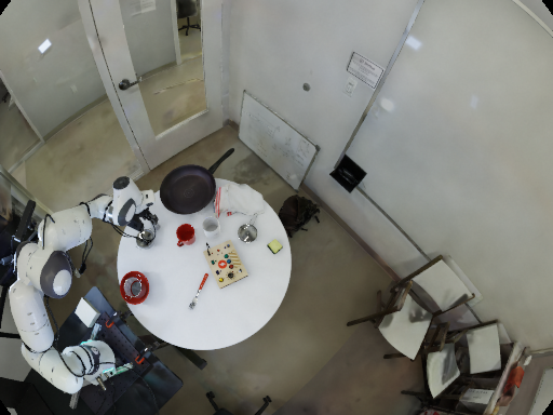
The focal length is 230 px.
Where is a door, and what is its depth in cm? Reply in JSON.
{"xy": [159, 35], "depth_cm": 114.7}
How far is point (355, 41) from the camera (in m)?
0.951
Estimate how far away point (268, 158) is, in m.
2.220
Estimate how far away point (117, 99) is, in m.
1.272
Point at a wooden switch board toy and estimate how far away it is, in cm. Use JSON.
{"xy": [233, 268], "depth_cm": 104.1}
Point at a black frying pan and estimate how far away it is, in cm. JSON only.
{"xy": [191, 196], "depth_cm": 120.6}
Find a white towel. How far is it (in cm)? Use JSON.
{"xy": [238, 202], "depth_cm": 120.9}
